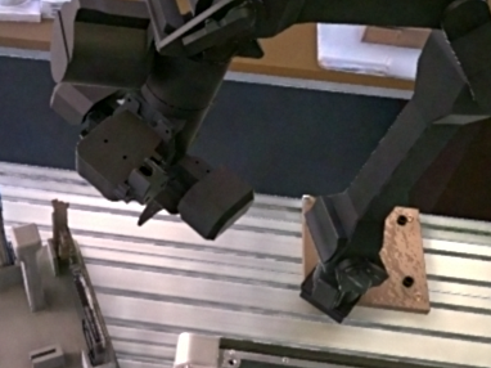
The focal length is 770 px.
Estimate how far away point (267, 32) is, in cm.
53.0
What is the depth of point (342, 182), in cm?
214.2
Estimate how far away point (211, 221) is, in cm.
60.0
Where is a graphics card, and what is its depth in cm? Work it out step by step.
Position in the image: (66, 251)
Opposite edges: (53, 199), (101, 365)
Apparent size = sqrt((101 - 53)^2 + (365 - 199)^2) = 173 px
Actual size: about 18.8 cm
Depth = focal length * actual size / apparent size = 770 * 18.8 / 173 = 83.7 cm
